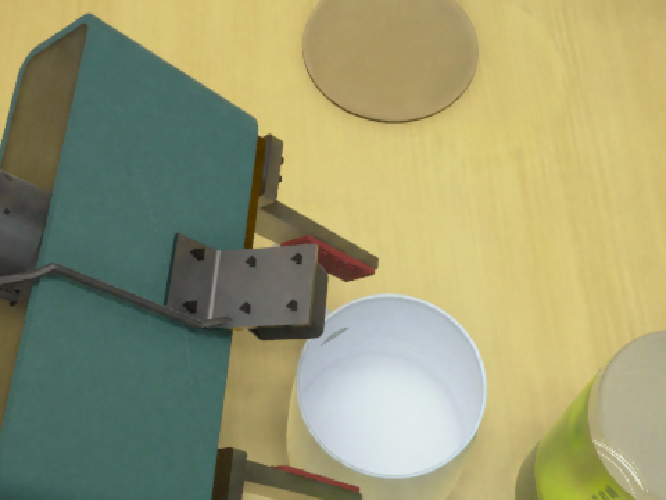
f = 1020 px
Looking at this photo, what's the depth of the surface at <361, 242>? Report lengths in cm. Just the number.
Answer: 53.6
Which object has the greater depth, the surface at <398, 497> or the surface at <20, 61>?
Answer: surface at <20, 61>
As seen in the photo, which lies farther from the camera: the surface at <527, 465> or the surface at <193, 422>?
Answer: surface at <527, 465>
